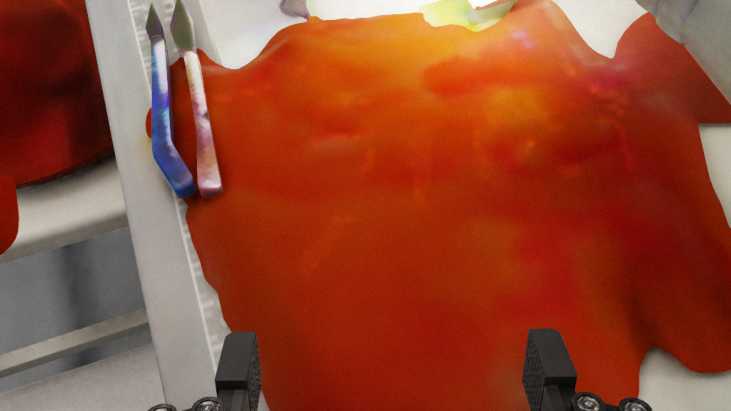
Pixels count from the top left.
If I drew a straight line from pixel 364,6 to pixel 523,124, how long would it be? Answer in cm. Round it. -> It comes to 12 cm.
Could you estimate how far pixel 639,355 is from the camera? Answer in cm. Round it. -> That's 26 cm.
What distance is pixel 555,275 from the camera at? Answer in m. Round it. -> Around 0.25 m.
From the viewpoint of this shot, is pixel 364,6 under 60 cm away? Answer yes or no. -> Yes
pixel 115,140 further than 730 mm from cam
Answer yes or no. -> No
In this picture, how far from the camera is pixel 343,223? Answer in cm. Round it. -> Roughly 28 cm.
